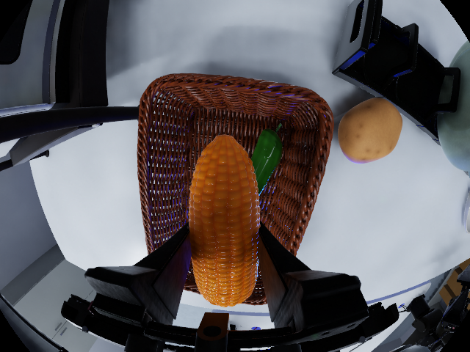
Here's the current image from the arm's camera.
Question: Measure the width of the corn cob seen at (216,251) from the image.
Answer: 4.5 centimetres

Question: What is the depth value of the black dish rack seen at (360,60)?
Answer: 14.5 centimetres

Question: What is the Euclidean distance between the corn cob seen at (216,251) and the black dish rack seen at (360,60)?
Answer: 23.4 centimetres

